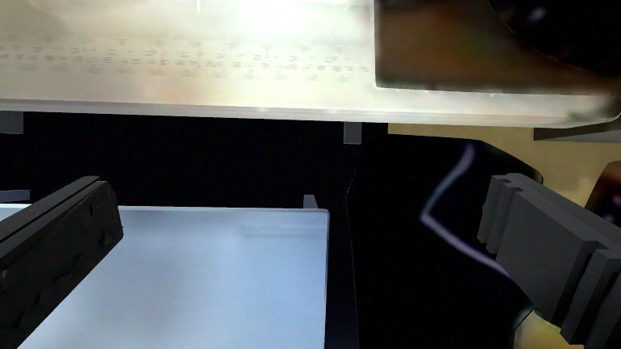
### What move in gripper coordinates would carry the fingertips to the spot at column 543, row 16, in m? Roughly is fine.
The fingertips will meet the spot at column 543, row 16 after a gripper-frame move of 0.16 metres right, 0.05 metres up and 0.17 metres forward.

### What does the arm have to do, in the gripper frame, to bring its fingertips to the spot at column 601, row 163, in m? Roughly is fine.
It's 0.34 metres right, 0.09 metres down and 0.27 metres forward.

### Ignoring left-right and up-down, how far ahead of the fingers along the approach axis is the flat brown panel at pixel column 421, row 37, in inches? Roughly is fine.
I'd say 7 inches.

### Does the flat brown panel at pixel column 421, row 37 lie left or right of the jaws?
Right, as far as I can tell.

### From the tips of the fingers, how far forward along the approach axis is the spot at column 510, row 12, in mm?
Approx. 176 millimetres.

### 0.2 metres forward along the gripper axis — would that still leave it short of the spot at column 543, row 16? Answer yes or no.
no

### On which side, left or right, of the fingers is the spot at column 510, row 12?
For the spot at column 510, row 12, it's right.

